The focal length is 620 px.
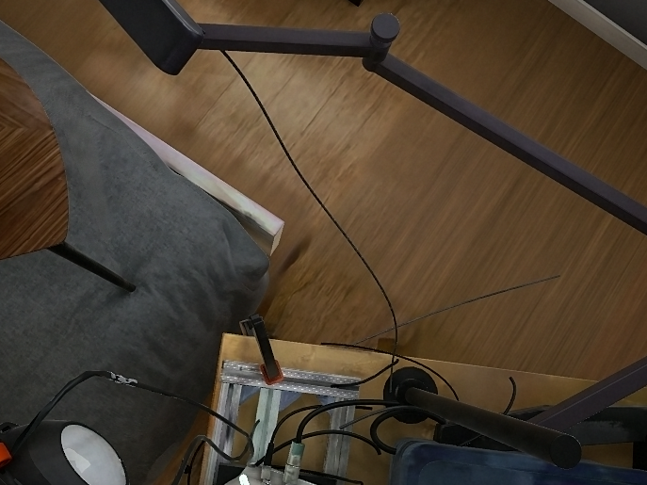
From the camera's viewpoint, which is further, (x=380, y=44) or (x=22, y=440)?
(x=380, y=44)

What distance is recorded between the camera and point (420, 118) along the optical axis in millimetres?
2040

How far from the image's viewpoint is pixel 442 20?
6.887 ft

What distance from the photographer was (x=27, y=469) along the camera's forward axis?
1.453 ft

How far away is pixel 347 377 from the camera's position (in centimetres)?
110.9

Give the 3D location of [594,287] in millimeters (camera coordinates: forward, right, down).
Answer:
(2021, 882, 147)

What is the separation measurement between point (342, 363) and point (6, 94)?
717mm

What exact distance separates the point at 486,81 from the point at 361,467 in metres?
1.433

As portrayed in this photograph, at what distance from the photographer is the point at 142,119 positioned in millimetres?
1938

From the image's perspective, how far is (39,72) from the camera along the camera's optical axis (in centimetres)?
148.6

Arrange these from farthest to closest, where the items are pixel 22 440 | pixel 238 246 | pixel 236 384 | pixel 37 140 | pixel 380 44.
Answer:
pixel 238 246 → pixel 236 384 → pixel 37 140 → pixel 380 44 → pixel 22 440

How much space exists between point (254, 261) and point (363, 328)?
1.930ft

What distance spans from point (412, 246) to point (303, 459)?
990 mm

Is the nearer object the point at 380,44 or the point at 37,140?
the point at 380,44

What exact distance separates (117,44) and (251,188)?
2.073 feet

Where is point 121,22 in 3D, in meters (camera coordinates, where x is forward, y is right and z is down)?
(0.492, -0.161, -0.176)

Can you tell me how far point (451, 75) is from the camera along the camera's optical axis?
6.803 ft

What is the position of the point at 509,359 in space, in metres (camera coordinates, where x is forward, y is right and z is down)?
(1.956, 0.584, 0.368)

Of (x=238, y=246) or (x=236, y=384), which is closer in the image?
(x=236, y=384)

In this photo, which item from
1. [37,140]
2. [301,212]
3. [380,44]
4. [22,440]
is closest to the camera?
[22,440]

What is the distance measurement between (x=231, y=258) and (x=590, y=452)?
84.6 cm

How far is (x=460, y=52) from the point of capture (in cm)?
208.9

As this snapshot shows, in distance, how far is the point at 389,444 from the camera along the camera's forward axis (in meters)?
1.136
